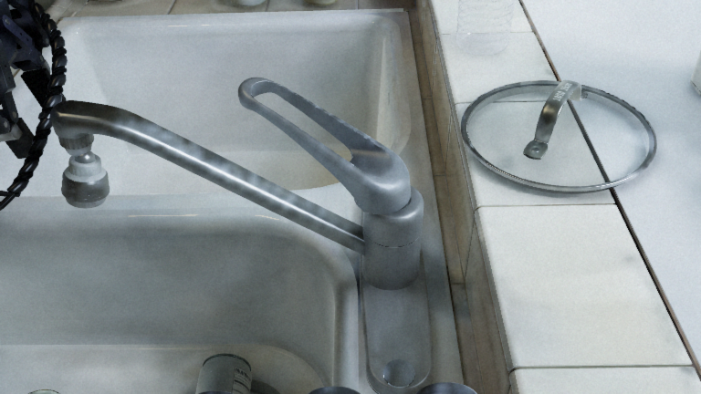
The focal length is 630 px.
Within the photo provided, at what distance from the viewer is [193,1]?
1051 millimetres

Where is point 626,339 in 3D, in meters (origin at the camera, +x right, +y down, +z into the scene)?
(0.179, 0.093, 0.406)

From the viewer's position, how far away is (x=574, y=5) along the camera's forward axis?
78.1 cm

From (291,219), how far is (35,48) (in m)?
0.268

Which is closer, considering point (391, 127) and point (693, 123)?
point (693, 123)

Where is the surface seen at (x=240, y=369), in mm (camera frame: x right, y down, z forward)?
(-119, 188, 679)

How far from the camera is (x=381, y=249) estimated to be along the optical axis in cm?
51.1

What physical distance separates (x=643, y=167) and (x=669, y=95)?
5.77 inches

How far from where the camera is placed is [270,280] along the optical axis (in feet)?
2.252

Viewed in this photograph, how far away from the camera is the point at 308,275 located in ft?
2.104

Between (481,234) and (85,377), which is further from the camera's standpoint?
(85,377)

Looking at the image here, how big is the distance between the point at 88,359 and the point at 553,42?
25.90 inches

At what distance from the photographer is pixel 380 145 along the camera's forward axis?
49.7 cm

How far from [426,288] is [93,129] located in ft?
0.976

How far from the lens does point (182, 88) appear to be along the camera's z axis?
3.465 ft

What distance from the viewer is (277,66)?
40.56 inches
